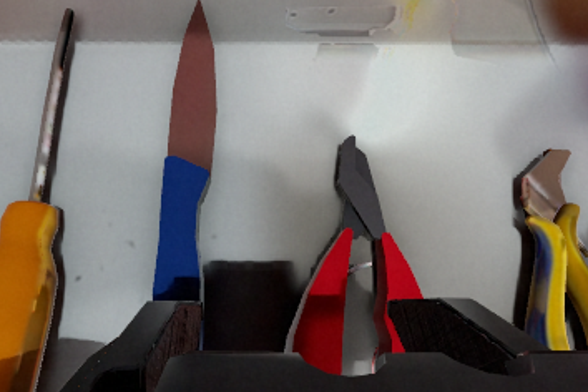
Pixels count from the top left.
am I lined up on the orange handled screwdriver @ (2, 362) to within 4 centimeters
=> no
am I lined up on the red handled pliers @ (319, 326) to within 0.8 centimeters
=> no
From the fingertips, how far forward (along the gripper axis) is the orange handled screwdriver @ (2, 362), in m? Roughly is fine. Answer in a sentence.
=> Along the gripper's pointing direction, the orange handled screwdriver @ (2, 362) lies ahead of the fingertips by 0.01 meters.
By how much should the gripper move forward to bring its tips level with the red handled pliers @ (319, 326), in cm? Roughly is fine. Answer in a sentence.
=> Looking down the gripper's axis, the fingertips are behind the red handled pliers @ (319, 326) by 2 centimeters.
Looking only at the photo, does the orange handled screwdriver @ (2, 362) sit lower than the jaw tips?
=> Yes.
